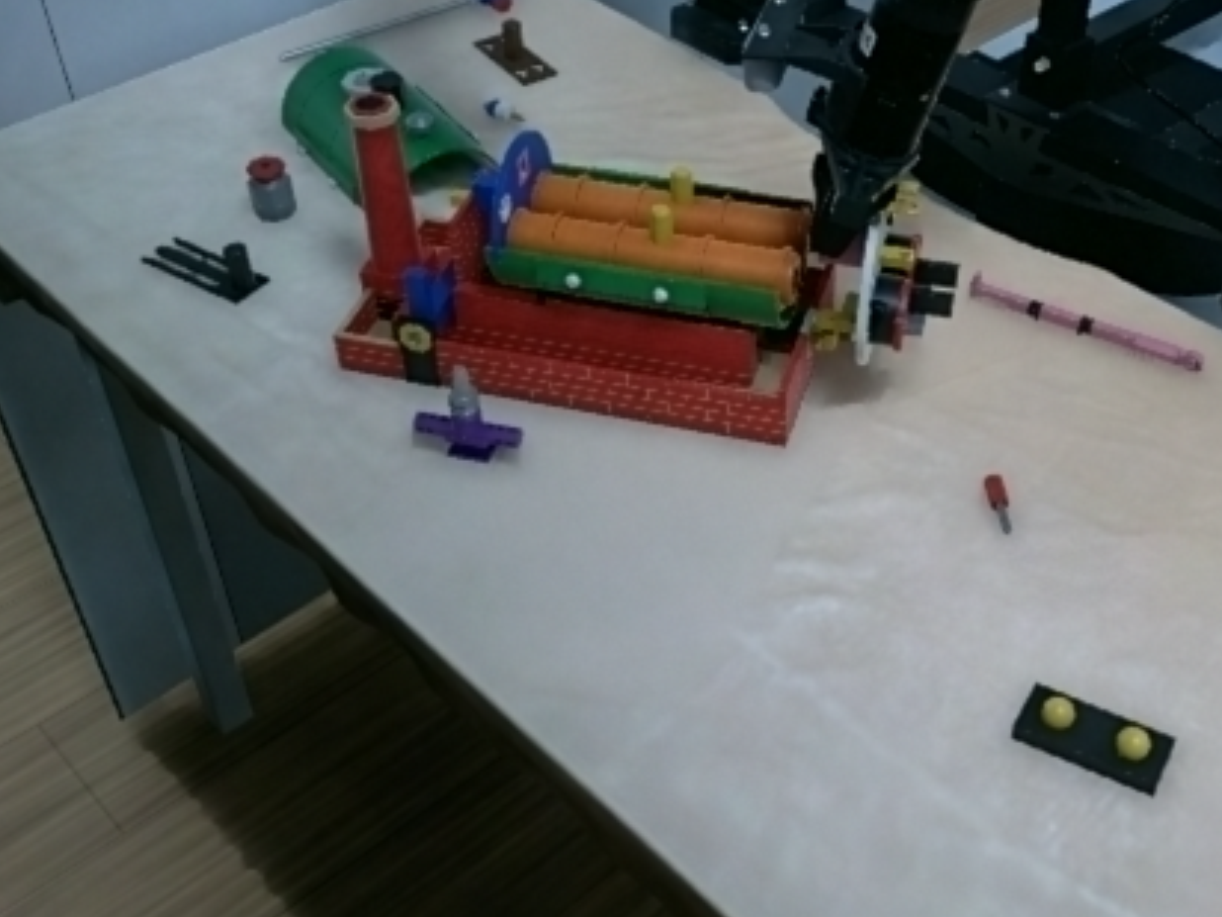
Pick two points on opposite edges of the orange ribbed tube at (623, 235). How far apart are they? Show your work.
Real size ≈ 20.3 cm
Opposite edges: (516, 210), (800, 276)
Size in the image = √((800 − 516)² + (276 − 210)²) = 292 px
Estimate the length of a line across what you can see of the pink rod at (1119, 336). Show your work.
Real size ≈ 18.2 cm
Opposite edges: (971, 282), (1203, 367)
Size in the image = √((1203 − 971)² + (367 − 282)²) = 247 px
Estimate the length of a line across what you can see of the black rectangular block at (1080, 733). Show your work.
Real size ≈ 8.4 cm
Opposite edges: (1020, 710), (1165, 767)
Size in the image = √((1165 − 1020)² + (767 − 710)²) = 156 px
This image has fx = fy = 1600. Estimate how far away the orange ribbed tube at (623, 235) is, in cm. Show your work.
Distance from the camera = focal length × real size / size in the image = 1600 × 20.3 / 292 = 111.2 cm
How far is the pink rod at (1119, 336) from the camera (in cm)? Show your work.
Distance from the camera = focal length × real size / size in the image = 1600 × 18.2 / 247 = 117.9 cm
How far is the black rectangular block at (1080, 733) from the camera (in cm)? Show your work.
Distance from the camera = focal length × real size / size in the image = 1600 × 8.4 / 156 = 86.2 cm
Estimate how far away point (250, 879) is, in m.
1.67
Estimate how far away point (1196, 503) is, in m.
1.05
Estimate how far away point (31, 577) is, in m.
1.99
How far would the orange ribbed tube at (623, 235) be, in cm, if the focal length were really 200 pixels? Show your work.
Distance from the camera = focal length × real size / size in the image = 200 × 20.3 / 292 = 13.9 cm
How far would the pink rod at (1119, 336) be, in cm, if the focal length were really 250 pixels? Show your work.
Distance from the camera = focal length × real size / size in the image = 250 × 18.2 / 247 = 18.4 cm
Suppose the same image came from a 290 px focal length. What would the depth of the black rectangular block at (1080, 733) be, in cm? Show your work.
Distance from the camera = focal length × real size / size in the image = 290 × 8.4 / 156 = 15.6 cm
